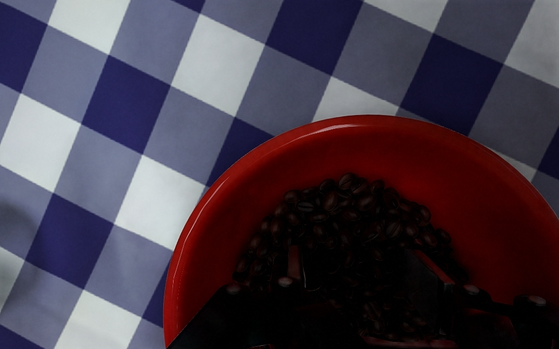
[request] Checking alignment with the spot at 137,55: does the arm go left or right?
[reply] Left.
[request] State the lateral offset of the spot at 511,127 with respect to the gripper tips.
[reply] 3.4 inches right.
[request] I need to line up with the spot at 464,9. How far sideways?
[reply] 2.4 inches right.
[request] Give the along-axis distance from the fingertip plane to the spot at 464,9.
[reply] ~1.2 inches.
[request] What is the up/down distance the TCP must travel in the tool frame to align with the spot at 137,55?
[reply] 4.3 inches up.
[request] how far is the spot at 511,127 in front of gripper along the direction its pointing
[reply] ~0.8 inches.
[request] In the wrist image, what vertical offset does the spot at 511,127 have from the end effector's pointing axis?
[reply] 2.7 inches up.
